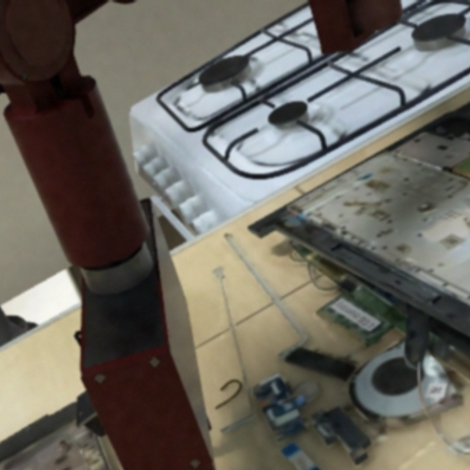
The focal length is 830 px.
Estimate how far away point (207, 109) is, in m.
1.345
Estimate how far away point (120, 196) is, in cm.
40.7
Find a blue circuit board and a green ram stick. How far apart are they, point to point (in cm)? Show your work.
Blue circuit board: at (288, 406), depth ≈ 60.3 cm
Green ram stick: at (371, 331), depth ≈ 63.2 cm
Gap in the image plane ≈ 8.5 cm
Depth gap = 63.2 − 60.3 = 2.9 cm
Total distance = √(gap in the image plane² + depth gap²) = √(8.5² + 2.9²) = 9.0 cm
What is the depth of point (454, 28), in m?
1.165
